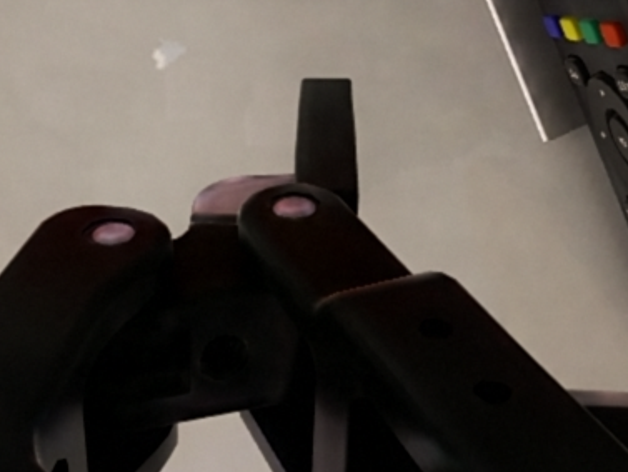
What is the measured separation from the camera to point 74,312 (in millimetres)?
105

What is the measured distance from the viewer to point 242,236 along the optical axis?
12.2cm

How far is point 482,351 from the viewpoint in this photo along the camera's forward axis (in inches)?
3.77

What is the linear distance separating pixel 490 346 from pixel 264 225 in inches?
1.25

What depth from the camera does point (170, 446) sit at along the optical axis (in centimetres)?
12.9

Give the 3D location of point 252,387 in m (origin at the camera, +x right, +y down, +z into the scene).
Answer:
(-0.007, 0.016, 0.127)

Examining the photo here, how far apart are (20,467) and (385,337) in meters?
0.030

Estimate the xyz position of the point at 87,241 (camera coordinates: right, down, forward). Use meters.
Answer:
(-0.022, 0.001, 0.116)

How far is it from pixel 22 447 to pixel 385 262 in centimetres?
4.0

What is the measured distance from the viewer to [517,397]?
0.091 m

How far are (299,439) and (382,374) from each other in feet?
0.113

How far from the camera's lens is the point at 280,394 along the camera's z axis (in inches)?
5.07

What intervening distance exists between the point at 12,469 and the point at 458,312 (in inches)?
1.50

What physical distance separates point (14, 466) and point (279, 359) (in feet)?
0.141

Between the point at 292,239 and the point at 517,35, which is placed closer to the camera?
the point at 292,239

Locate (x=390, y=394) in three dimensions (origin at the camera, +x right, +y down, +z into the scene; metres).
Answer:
(0.006, 0.012, 0.094)

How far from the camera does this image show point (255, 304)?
0.122m

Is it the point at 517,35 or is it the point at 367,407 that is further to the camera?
the point at 517,35

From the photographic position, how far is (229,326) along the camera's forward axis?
122 mm

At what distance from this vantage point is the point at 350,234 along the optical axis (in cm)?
11.8
